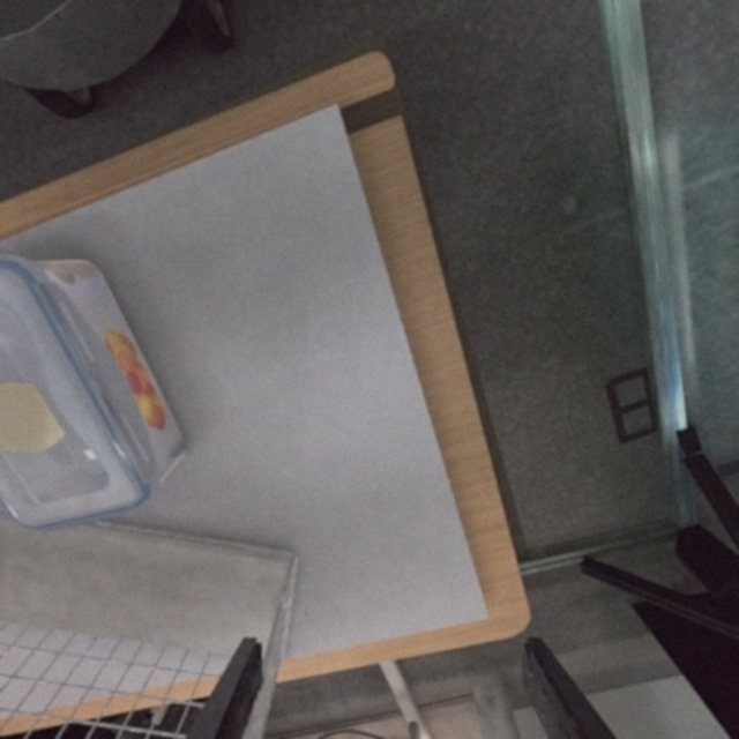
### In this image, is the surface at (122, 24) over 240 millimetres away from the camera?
yes

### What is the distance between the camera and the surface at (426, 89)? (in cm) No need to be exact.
Somewhere near 74 centimetres.

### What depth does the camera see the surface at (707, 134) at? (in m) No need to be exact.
0.75 metres.

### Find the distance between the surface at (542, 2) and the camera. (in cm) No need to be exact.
It's 69 centimetres away.

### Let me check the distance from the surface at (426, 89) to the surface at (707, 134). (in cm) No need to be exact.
Best guess: 57 centimetres.

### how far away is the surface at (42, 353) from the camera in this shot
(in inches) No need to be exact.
About 9 inches.

